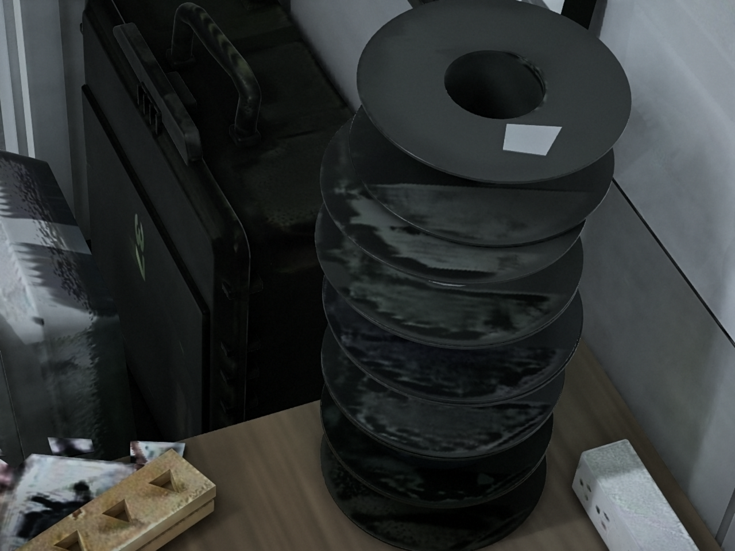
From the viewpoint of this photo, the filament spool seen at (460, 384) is 1.28 m away.
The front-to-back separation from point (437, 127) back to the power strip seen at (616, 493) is 0.24 m.
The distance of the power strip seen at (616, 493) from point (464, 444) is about 0.17 m.
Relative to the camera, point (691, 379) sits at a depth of 1.43 m.
